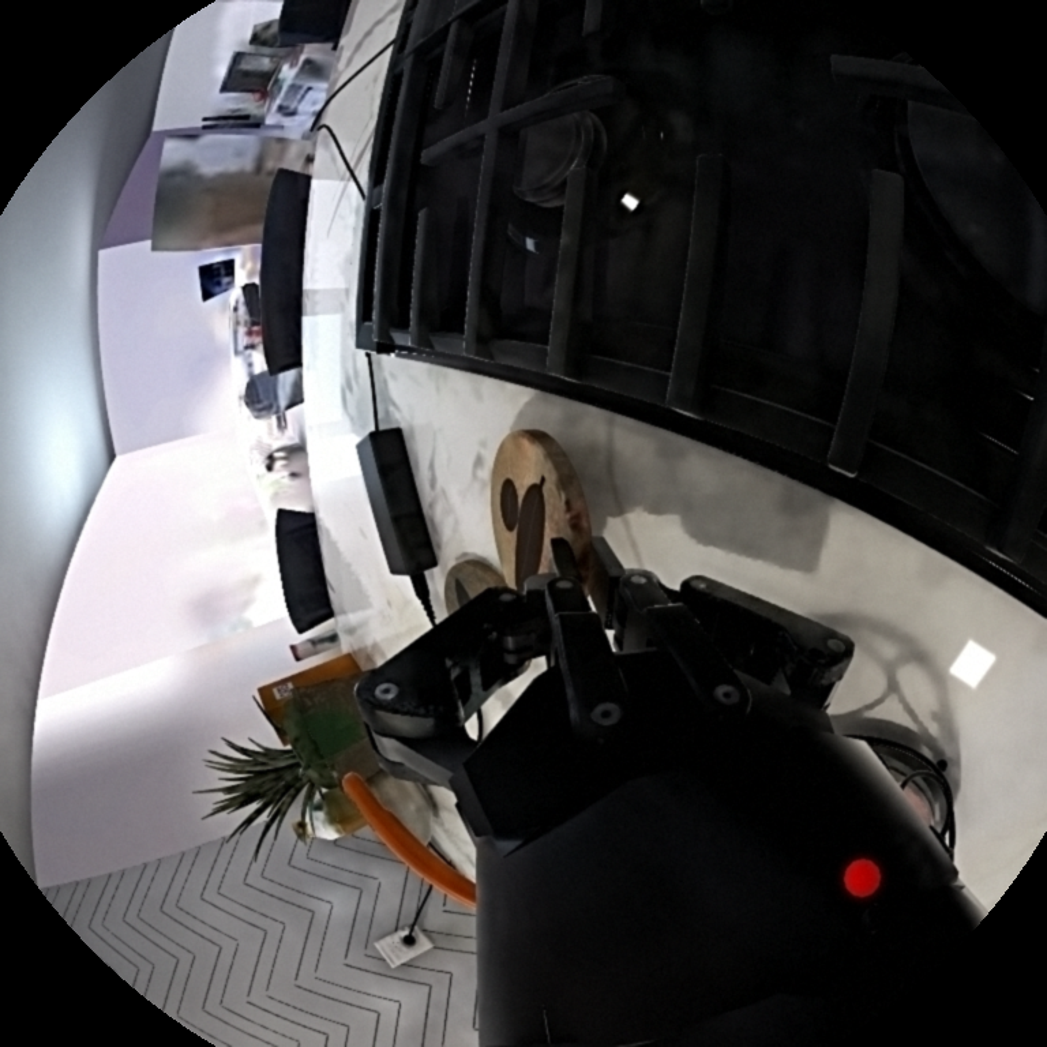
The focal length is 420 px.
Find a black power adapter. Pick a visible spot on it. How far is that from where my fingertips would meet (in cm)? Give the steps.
Where the fingertips would meet: pixel (575, 559), depth ≈ 17.3 cm
Black power adapter: pixel (390, 484), depth ≈ 33.3 cm
Forward = object depth - fingertip depth = 33.3 - 17.3 = 16.0 cm
Right of the fingertips ≈ -13.1 cm
Down from the fingertips ≈ -4.7 cm
Total distance = √(forward² + right² + down²) = √(16.0² + (-13.1)² + (-4.7)²) = 21.2 cm
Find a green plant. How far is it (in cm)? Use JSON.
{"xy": [333, 740], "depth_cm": 49.3}
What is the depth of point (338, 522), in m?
0.58
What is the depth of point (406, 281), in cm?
27.3
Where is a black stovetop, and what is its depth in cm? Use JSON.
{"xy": [577, 315], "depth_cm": 15.2}
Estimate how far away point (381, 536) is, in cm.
36.2
